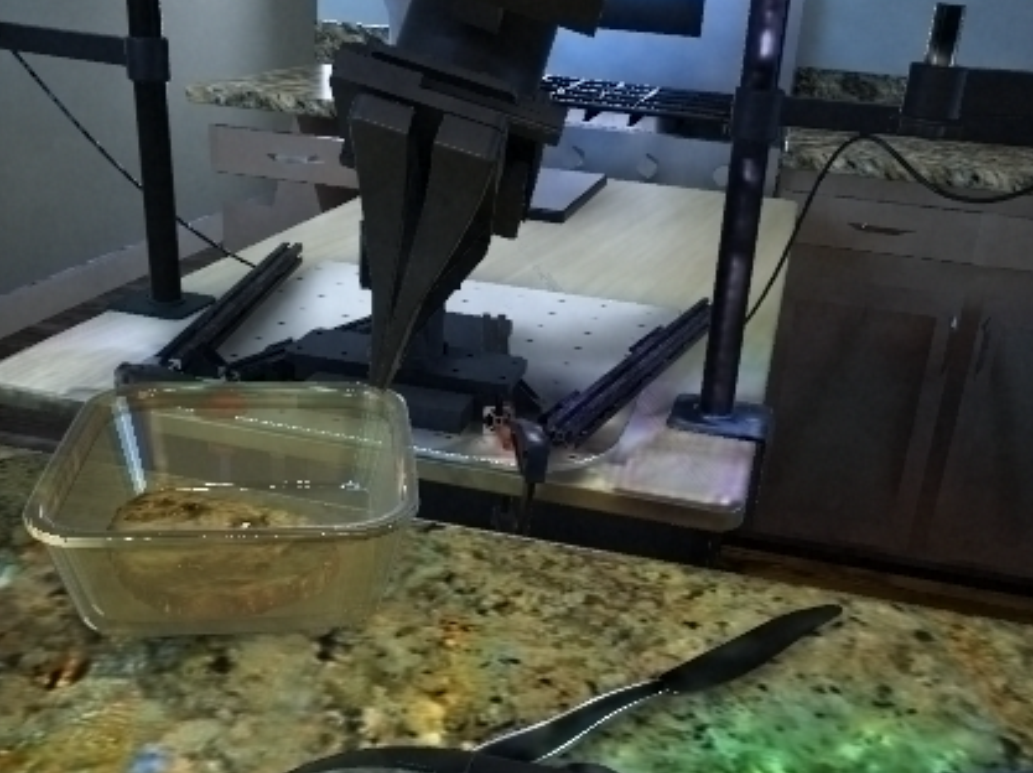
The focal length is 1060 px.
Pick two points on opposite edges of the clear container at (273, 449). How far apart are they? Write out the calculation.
Actual size ≈ 15.8 cm
Edge pixels: (24, 509), (418, 509)
Size in pixels = 418 − 24 = 394 px
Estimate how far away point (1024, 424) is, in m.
2.032
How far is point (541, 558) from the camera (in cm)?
54.0
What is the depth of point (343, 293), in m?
1.176
